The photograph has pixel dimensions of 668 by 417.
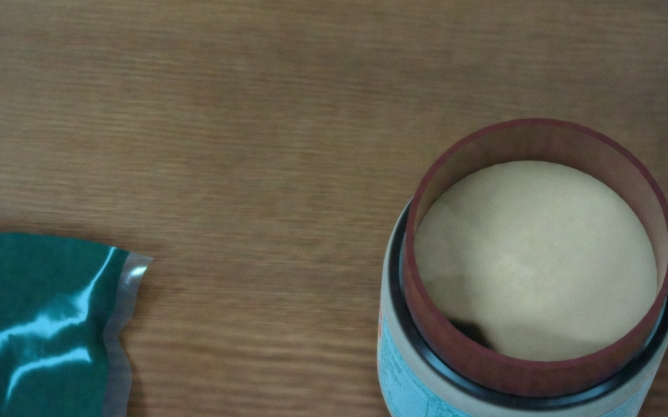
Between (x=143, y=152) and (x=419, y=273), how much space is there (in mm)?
124

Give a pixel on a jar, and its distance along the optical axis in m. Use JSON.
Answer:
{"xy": [553, 288], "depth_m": 0.623}

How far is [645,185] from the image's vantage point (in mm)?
616

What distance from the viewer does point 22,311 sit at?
2.196 feet

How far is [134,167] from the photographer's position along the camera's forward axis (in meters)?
0.70

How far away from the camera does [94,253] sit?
679 mm

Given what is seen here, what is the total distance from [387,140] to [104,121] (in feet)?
0.24

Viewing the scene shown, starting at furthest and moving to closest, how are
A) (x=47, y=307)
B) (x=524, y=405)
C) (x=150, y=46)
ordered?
(x=150, y=46), (x=47, y=307), (x=524, y=405)

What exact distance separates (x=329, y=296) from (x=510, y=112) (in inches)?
2.70

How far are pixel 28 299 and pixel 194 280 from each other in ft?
0.14

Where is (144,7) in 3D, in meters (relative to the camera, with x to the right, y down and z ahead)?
(-0.049, -0.052, 0.721)

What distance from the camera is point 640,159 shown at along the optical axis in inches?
27.84

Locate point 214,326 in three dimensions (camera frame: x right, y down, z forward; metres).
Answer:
(-0.029, 0.029, 0.687)

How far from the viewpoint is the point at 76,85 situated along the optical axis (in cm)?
71.1

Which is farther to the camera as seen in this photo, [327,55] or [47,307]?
[327,55]

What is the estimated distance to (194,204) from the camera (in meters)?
0.70

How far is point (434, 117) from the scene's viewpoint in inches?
27.96

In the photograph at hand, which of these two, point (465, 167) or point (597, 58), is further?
point (597, 58)
